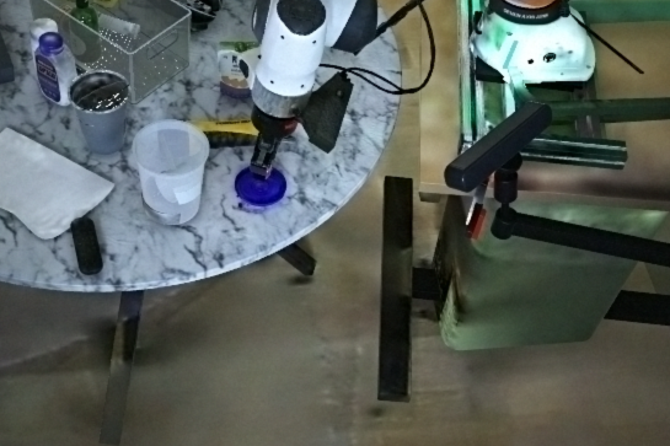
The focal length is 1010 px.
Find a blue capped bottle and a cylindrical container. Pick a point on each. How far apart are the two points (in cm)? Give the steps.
Blue capped bottle: at (59, 66), depth: about 167.2 cm
Cylindrical container: at (102, 111), depth: about 158.5 cm
Difference in the image plane: about 12.2 cm
Depth difference = 167.2 - 158.5 = 8.7 cm
Distance = sqrt(difference in the image plane^2 + depth difference^2) = sqrt(12.2^2 + 8.7^2) = 15.0 cm
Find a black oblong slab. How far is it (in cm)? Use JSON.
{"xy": [86, 252], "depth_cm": 154.2}
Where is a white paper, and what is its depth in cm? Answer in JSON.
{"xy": [26, 182], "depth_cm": 163.1}
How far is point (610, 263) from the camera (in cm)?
215.6
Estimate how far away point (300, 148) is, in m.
1.751
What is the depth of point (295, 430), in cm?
219.9
